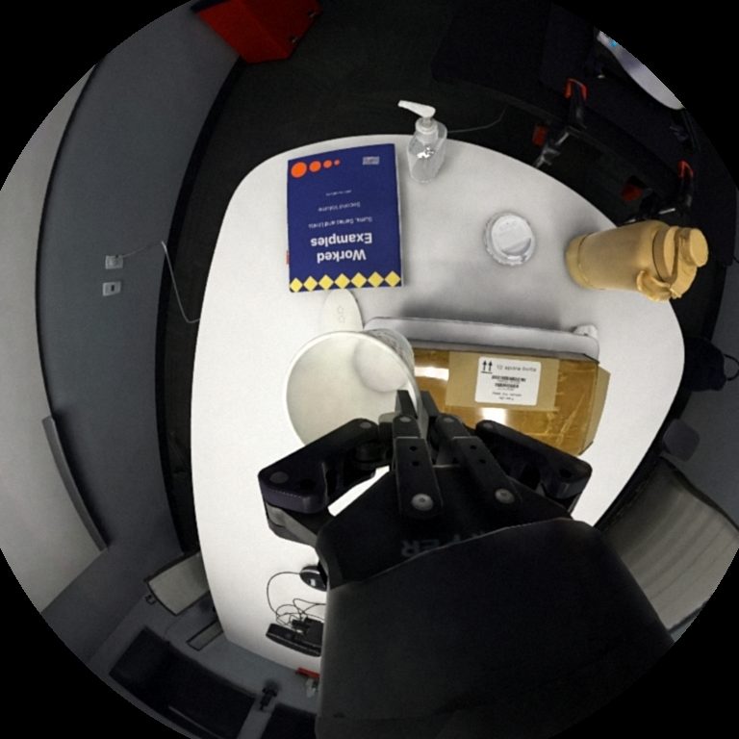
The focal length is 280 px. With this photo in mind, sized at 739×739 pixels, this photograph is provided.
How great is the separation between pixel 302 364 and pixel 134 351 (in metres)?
1.746

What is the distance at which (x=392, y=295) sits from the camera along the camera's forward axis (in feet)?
1.502

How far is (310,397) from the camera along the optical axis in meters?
0.193

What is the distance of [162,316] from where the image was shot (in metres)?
1.407

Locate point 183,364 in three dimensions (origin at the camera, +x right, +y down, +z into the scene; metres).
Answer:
(-1.179, -0.034, 1.525)

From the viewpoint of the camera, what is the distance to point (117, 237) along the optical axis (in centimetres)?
87.6

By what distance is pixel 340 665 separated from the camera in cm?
2.8

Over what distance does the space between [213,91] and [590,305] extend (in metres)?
1.962

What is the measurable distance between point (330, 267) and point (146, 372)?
5.597 ft

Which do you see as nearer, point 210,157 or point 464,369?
point 464,369

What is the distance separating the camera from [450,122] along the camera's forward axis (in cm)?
87.8

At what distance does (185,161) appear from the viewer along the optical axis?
3.336 ft

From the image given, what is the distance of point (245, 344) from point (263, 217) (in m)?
0.255

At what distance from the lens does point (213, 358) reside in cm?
56.9

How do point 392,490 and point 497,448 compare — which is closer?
point 392,490

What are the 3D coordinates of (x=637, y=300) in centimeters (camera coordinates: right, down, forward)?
(51.1, -13.1, 35.5)

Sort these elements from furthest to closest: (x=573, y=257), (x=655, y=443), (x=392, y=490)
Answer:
(x=655, y=443), (x=573, y=257), (x=392, y=490)
